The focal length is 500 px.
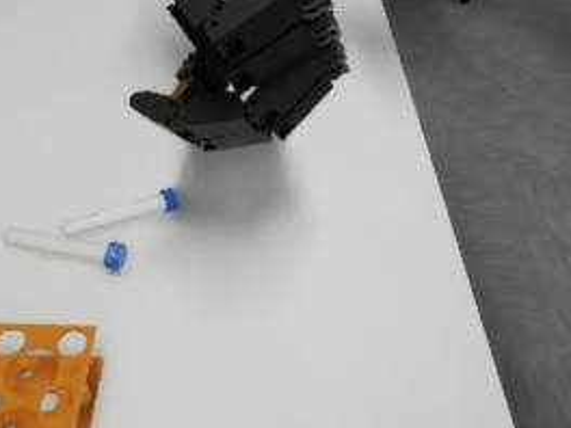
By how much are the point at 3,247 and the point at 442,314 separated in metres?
0.376

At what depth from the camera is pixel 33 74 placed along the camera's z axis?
56.6 centimetres

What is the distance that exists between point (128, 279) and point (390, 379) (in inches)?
8.85

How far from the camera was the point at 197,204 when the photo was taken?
0.481 meters

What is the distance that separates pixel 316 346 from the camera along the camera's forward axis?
1.331 ft

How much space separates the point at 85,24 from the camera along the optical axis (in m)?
0.646

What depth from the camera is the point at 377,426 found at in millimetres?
373

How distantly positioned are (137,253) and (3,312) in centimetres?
10.6

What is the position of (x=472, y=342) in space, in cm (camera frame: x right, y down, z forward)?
(16.0, 10.8, 43.0)

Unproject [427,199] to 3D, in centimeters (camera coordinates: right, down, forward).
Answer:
(15.2, -1.6, 53.3)

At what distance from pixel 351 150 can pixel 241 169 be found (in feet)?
0.435

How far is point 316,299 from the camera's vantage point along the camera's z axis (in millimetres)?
434

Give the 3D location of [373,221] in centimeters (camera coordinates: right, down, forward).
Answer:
(8.8, 0.6, 50.1)

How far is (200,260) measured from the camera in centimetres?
44.1

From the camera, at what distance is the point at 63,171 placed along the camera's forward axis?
482mm

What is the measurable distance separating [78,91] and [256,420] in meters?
0.404

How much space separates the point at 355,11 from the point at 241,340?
59.3 centimetres

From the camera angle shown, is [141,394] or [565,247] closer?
[141,394]

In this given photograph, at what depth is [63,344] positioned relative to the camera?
37.7 centimetres
